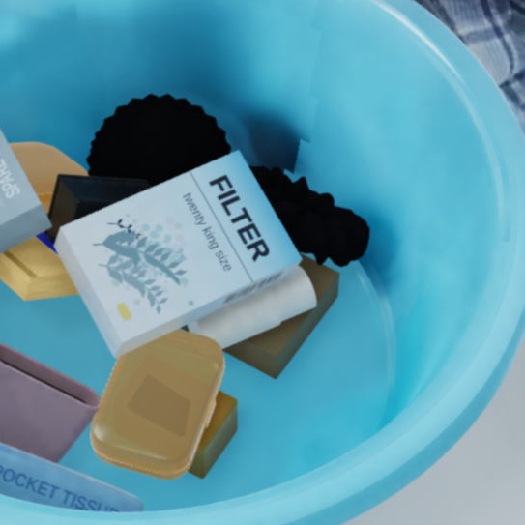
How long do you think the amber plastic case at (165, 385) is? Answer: 2.5 in
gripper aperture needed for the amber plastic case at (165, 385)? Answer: 1.8 in
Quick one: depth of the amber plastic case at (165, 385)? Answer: 27.3 in
